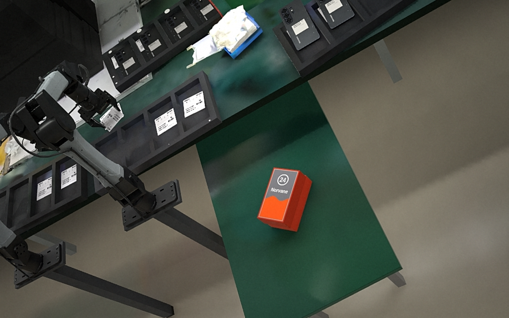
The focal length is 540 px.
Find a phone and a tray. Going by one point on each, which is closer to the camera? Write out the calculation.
Phone: at (302, 28), depth ≈ 164.1 cm
Tray: at (169, 38), depth ≈ 197.7 cm
Comparison: 164.1 < 197.7
Closer to the camera: phone
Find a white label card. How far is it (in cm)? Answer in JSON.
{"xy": [114, 119], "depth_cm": 179.0}
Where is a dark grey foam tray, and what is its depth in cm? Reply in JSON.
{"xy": [139, 135], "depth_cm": 182.3}
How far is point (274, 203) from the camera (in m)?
1.58
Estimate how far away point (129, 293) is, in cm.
209.8
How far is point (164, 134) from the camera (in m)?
1.76
